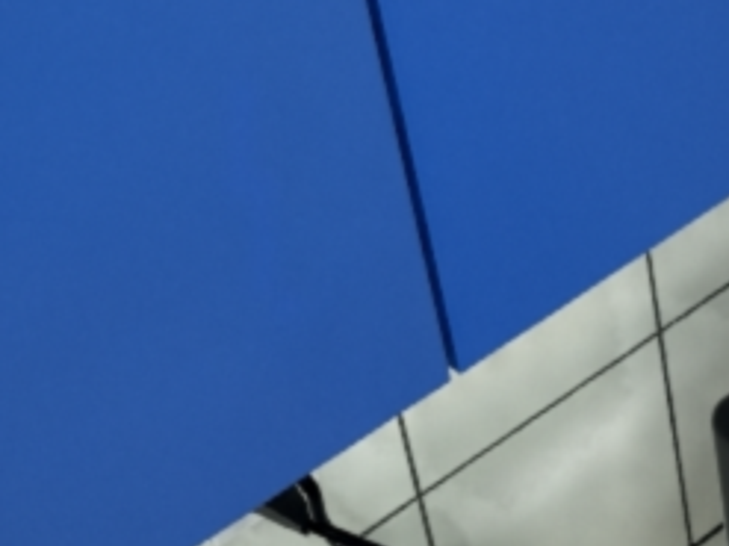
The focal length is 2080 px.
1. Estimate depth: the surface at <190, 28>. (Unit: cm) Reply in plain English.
58.5 centimetres, roughly.
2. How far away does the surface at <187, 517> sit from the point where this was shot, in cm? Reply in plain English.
It's about 66.0 centimetres away.
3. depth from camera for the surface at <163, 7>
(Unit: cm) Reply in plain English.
It's 57.7 centimetres away.
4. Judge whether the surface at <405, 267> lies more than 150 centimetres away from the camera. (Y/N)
N.
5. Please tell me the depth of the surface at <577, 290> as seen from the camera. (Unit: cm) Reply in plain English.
72.7 centimetres or so.
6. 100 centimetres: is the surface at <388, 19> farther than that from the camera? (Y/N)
N.
